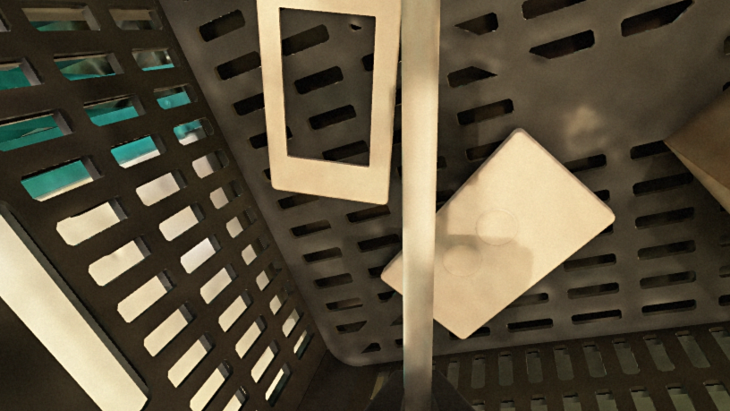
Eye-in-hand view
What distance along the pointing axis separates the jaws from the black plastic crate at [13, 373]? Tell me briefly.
The black plastic crate at [13, 373]: 0.7 inches.

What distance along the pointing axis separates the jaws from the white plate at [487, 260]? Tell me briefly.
The white plate at [487, 260]: 5.2 inches.

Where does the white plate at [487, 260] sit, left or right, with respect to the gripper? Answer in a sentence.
I'm going with right.

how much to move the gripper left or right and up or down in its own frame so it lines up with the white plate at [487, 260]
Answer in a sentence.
Move 1.7 inches right and 0.6 inches down.

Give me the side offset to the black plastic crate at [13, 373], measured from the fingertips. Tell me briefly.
Approximately 5.1 inches left.

